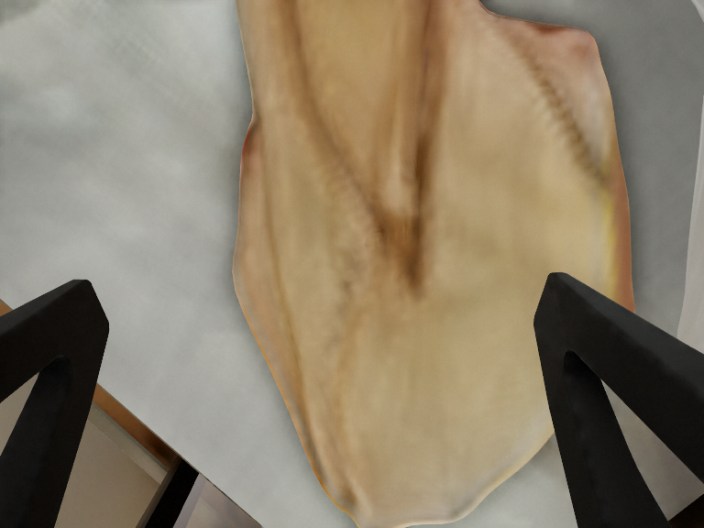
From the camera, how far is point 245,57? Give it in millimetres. 146 millimetres.
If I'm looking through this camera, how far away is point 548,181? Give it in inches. 5 inches.
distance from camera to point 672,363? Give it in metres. 0.06 metres.
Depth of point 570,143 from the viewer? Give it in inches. 6 inches.
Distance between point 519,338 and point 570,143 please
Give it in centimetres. 6 centimetres.
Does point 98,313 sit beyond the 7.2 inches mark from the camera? No.
